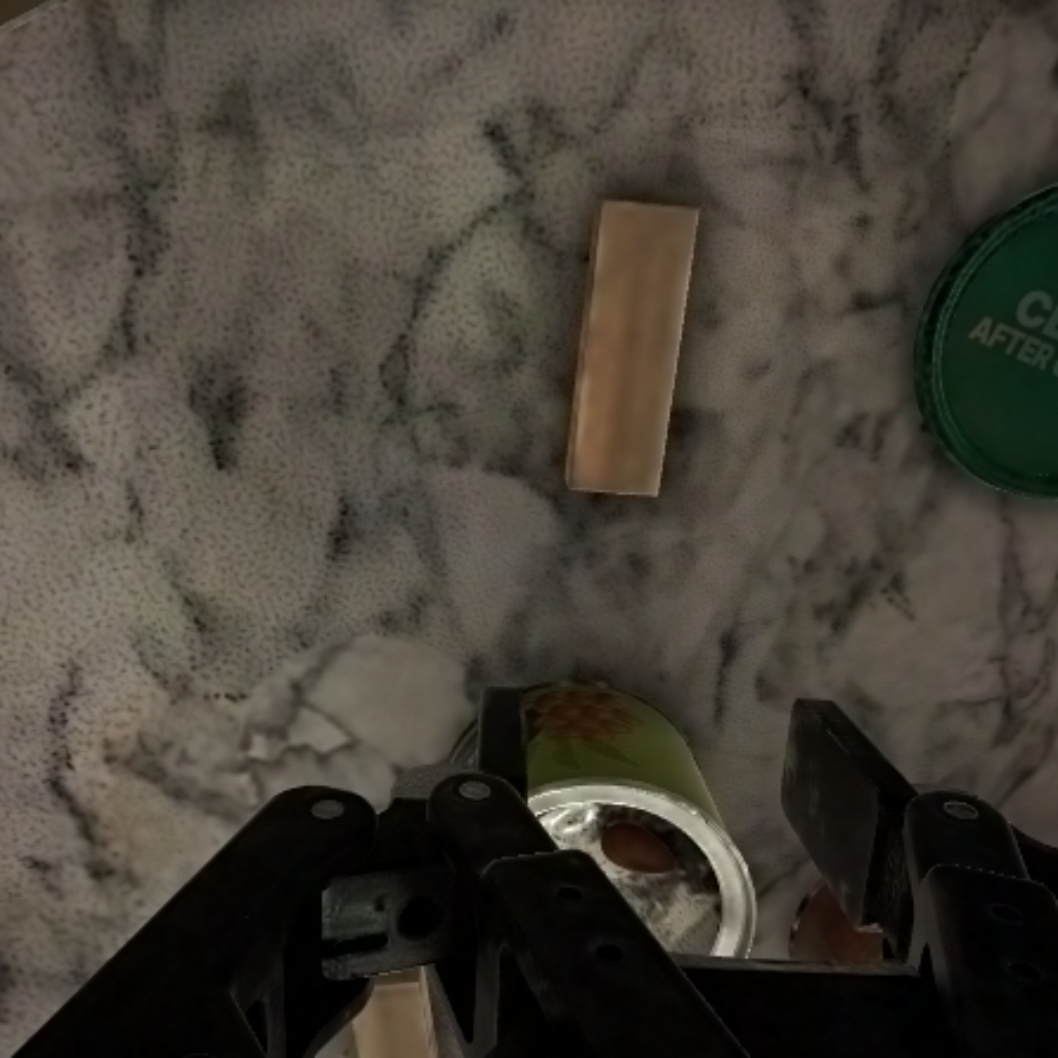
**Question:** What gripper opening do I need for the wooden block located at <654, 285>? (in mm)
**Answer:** 26 mm

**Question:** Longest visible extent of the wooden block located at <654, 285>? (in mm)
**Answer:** 75 mm

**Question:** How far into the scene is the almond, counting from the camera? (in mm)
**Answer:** 259 mm

